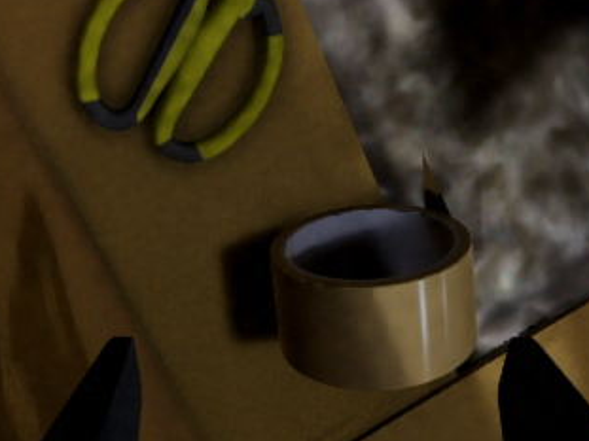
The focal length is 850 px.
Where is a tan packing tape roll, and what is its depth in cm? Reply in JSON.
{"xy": [408, 326], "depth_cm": 34.6}
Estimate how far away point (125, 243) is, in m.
0.401
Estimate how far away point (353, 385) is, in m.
0.354
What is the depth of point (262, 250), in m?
0.421
